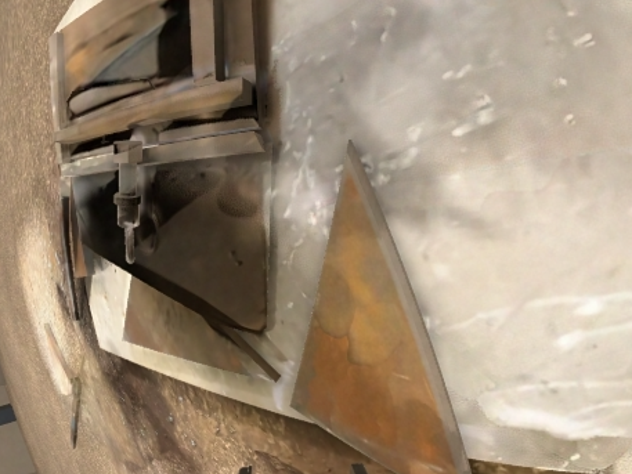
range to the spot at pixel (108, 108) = 0.387 metres
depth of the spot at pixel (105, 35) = 0.363 metres
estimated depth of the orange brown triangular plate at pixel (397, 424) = 0.312 metres
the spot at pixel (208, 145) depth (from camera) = 0.357 metres
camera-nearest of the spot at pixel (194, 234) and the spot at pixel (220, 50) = the spot at pixel (220, 50)
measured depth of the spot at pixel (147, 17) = 0.351 metres
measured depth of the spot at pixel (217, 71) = 0.337 metres
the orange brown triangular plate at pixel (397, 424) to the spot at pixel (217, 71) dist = 0.335 metres
